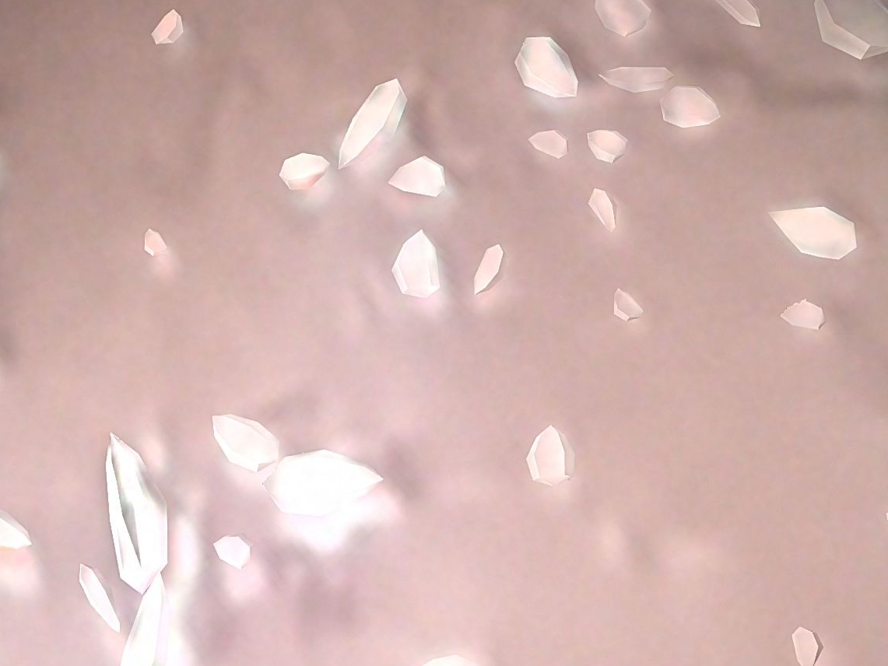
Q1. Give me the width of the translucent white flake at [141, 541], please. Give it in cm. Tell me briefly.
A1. The real-world width of the translucent white flake at [141, 541] is close to 1.1 centimetres.

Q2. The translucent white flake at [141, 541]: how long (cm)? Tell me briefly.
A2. The physical length of the translucent white flake at [141, 541] comes to roughly 2.6 centimetres.

